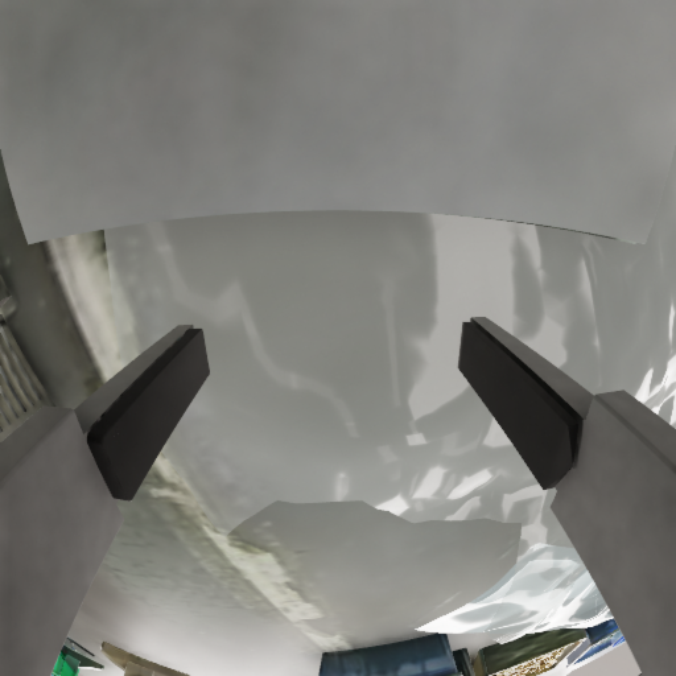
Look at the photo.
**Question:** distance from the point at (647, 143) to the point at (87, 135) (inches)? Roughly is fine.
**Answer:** Straight line: 7in.

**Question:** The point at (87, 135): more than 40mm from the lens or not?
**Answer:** Yes.

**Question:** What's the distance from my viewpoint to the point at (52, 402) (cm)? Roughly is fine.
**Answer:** Around 14cm.

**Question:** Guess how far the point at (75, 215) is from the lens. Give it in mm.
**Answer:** Close to 87mm.

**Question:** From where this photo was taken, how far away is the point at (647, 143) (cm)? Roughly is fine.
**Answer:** Looks like 7cm.

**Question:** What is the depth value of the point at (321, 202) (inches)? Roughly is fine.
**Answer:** Its depth is about 4in.

